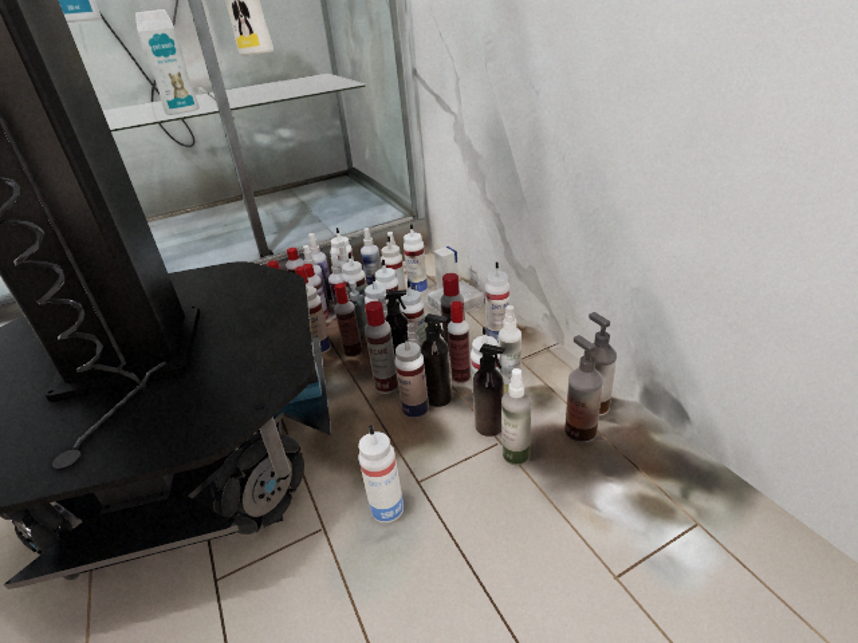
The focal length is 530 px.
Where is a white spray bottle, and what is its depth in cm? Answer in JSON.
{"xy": [520, 449], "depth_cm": 84.4}
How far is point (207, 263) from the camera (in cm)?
135.1
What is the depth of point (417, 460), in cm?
89.3
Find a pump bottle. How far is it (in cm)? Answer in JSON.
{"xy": [585, 423], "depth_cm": 86.8}
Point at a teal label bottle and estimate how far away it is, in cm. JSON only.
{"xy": [173, 83], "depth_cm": 114.3}
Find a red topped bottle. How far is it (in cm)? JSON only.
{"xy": [463, 338], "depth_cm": 99.2}
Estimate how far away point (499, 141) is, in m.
1.084
